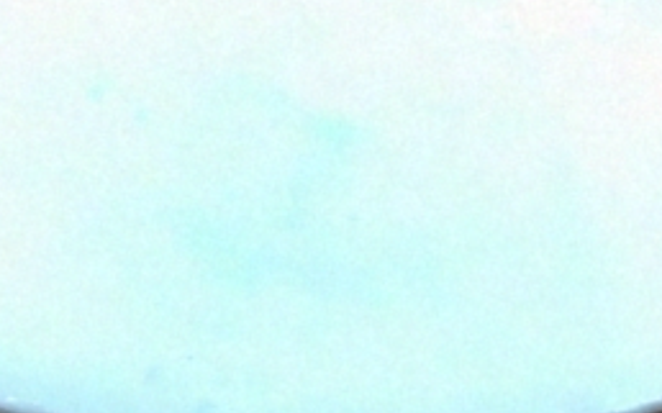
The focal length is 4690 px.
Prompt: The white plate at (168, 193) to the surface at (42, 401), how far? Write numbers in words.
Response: Five centimetres

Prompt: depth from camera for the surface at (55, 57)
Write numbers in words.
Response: Sixty-five centimetres

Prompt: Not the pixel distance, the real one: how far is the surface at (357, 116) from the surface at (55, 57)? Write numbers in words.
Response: Four centimetres

